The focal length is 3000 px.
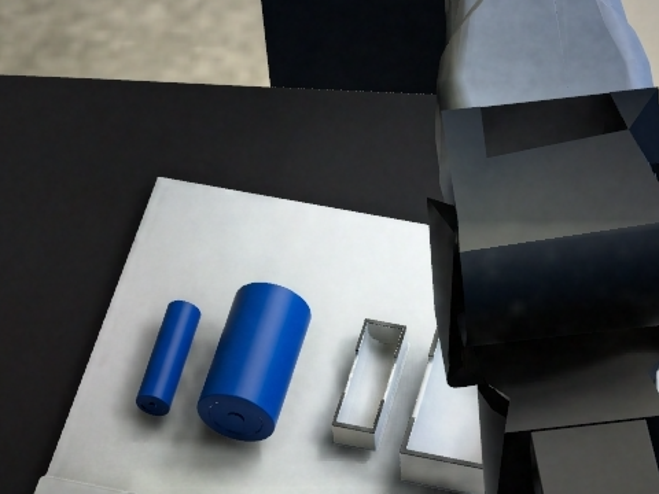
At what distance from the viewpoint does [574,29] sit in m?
0.909

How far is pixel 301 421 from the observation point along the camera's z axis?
1.232 m

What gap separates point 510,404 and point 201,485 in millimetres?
332

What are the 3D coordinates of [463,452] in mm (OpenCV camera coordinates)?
(54, 83, 1219)

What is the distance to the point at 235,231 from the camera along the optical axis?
4.242 ft

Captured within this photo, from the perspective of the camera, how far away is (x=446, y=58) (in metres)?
0.911

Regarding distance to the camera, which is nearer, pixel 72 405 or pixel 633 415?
pixel 633 415

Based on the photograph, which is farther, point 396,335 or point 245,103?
point 245,103

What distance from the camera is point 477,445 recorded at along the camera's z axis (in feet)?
3.998

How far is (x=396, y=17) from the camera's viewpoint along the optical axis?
1.402 metres

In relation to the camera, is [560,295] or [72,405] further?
[72,405]

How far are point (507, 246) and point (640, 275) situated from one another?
4.1 cm

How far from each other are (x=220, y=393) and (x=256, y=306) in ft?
0.144

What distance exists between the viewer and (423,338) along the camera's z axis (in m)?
1.254

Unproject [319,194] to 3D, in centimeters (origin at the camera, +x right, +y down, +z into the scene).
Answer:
(-0.5, -2.3, 131.2)

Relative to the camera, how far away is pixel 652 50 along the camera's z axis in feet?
6.868

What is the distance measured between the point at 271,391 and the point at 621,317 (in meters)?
0.331
